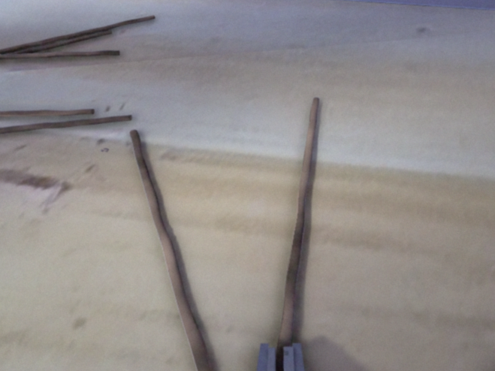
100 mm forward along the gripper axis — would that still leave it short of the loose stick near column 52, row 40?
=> Yes.
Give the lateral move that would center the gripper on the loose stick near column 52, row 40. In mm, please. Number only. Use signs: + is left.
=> +240
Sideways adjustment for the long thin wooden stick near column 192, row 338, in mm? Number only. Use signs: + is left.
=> +41
